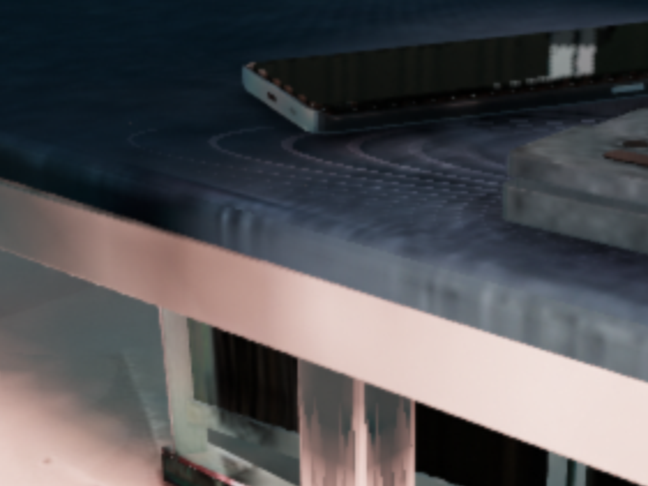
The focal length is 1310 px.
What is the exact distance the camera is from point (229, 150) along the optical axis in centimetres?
36.0

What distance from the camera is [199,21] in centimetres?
55.5

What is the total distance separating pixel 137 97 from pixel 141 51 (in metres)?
0.078

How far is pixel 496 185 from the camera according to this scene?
0.324 metres

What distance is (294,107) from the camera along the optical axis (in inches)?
14.89

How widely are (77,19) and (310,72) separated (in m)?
0.197

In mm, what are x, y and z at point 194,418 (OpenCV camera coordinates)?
(-163, 221, 1648)

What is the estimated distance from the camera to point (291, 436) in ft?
5.114

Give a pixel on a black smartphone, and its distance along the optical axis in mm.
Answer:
(593,54), 423 mm

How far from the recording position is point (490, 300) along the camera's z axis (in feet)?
0.875

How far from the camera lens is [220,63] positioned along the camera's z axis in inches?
18.56

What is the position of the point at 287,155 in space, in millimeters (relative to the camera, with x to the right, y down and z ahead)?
(-10, -24, 354)

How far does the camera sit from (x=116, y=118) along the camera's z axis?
1.305ft

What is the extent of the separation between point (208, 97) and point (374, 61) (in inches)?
2.15

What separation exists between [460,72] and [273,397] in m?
1.194
